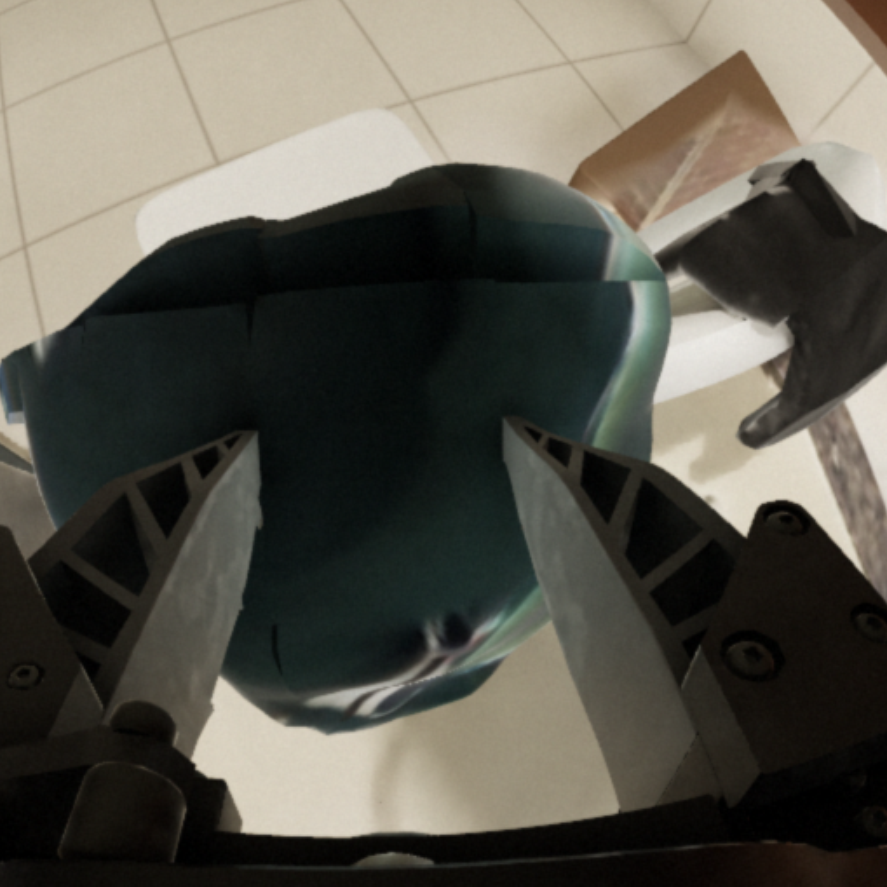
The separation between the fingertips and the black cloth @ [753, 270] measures 12.3 centimeters.
